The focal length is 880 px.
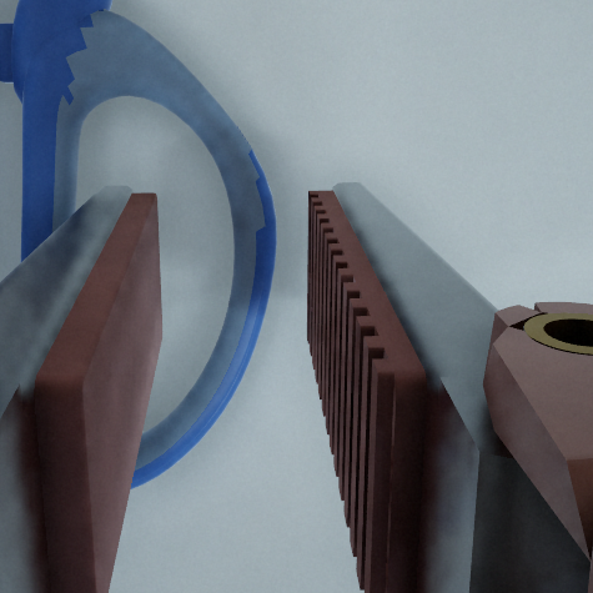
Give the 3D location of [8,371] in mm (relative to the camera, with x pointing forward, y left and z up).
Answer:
(54, 18, -5)

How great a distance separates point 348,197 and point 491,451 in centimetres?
6.0

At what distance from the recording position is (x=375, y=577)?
2.41 inches

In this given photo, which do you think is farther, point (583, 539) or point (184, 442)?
point (184, 442)

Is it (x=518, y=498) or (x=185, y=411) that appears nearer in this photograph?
(x=518, y=498)

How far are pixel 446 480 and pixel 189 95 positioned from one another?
7.3 cm

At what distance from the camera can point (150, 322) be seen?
0.098 m

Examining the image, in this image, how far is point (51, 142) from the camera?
4.33 inches

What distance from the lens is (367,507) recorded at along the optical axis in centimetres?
6.2

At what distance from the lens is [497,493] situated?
0.044 metres

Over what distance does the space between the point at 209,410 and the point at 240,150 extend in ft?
0.113

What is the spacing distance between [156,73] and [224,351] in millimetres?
37

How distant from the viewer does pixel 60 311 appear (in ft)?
0.214

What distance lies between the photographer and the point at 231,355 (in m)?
0.116

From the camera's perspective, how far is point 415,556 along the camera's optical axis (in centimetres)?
6.0

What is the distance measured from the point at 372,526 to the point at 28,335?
0.087ft

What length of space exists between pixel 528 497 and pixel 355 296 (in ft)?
0.099

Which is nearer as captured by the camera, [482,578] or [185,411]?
[482,578]

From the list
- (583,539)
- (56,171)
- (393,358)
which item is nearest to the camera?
(583,539)

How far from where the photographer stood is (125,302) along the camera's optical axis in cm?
7.6

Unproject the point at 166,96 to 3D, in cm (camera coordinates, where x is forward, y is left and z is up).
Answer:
(11.1, 1.7, 2.6)

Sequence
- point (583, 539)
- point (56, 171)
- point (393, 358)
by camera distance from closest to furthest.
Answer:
point (583, 539), point (393, 358), point (56, 171)

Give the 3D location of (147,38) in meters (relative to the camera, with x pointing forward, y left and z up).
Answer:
(0.111, 0.019, 0.033)
